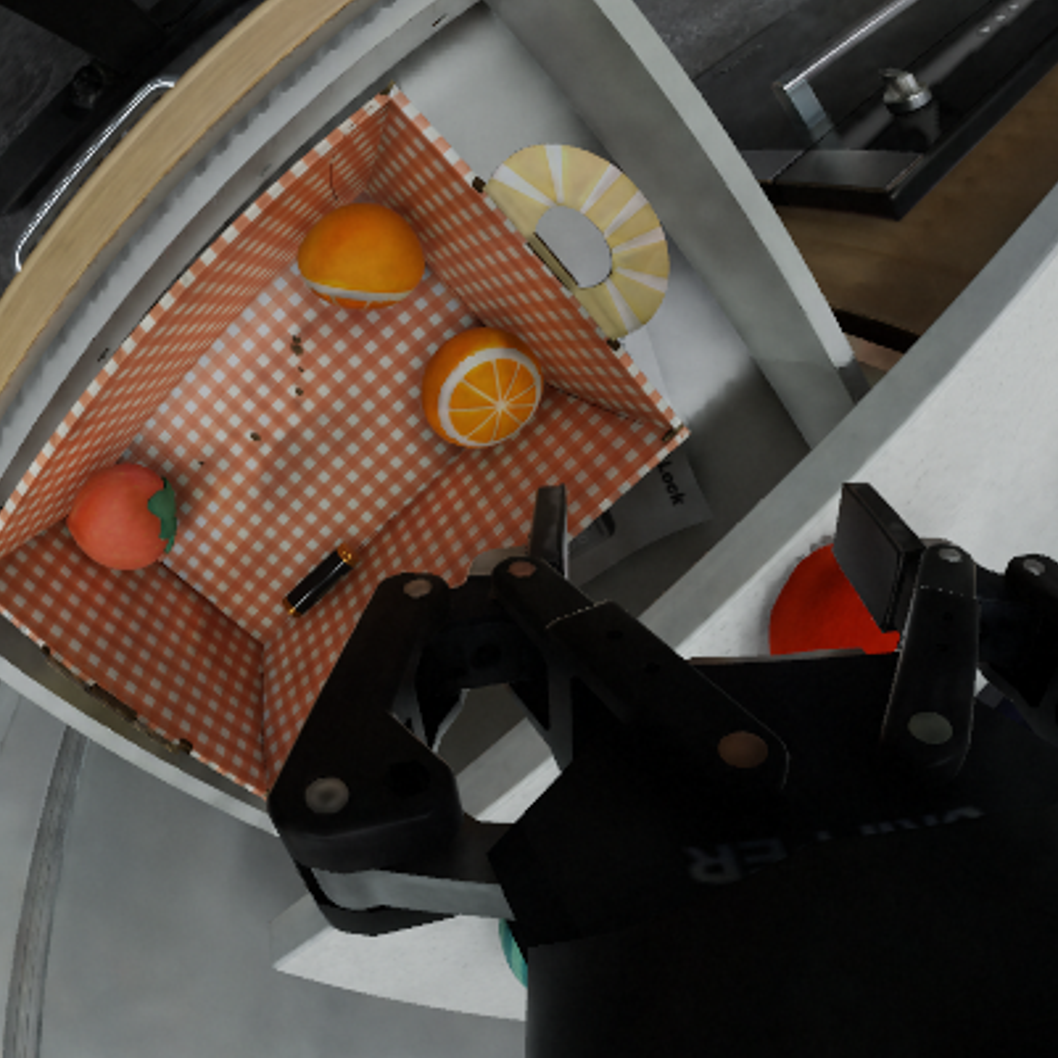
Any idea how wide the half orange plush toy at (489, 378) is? Roughly 57 mm
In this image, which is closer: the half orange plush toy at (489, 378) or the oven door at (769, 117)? The half orange plush toy
